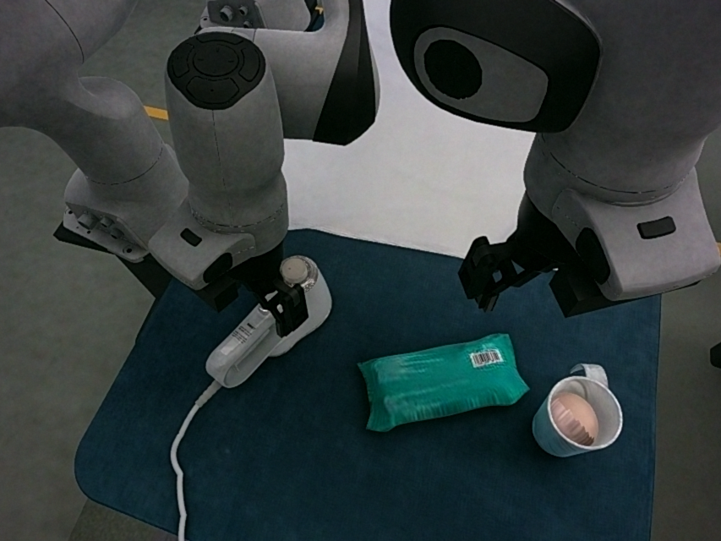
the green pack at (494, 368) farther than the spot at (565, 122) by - 38.0 cm
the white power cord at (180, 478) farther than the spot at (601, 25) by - 38.7 cm
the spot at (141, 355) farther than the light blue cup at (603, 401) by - 14.2 cm
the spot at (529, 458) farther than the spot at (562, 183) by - 32.0 cm
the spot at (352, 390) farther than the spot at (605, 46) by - 44.6 cm
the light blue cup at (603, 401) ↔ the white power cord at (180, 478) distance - 49.6 cm
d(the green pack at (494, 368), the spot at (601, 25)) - 48.1 cm
